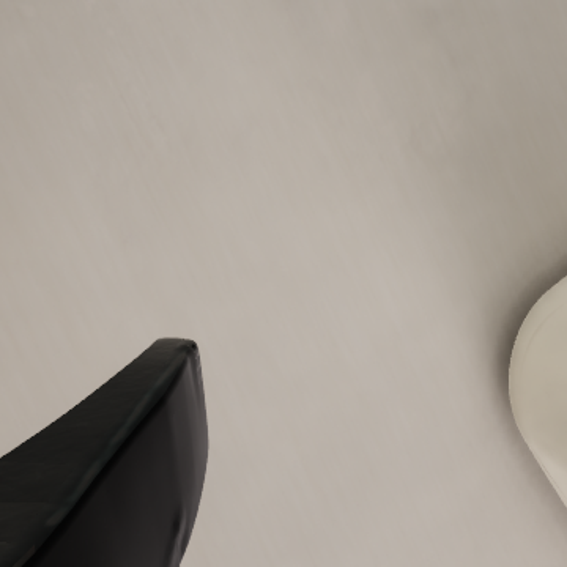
> Do you know how far the fingertips are from the spot at pixel column 216, row 140?
21.4 centimeters.
